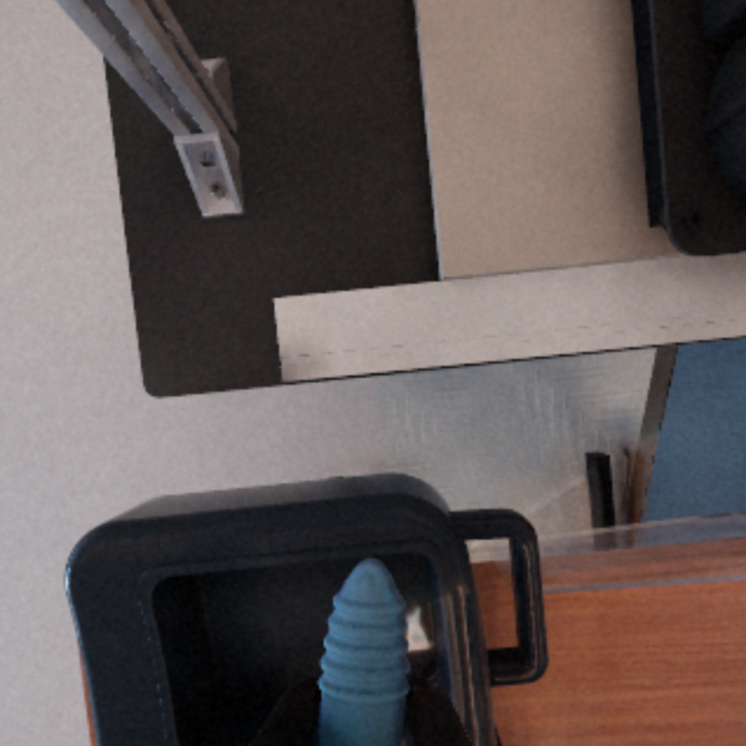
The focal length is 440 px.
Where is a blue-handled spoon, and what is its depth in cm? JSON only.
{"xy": [353, 669], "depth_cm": 11.5}
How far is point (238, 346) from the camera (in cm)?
21.4
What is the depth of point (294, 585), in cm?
19.8
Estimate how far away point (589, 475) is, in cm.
87.8
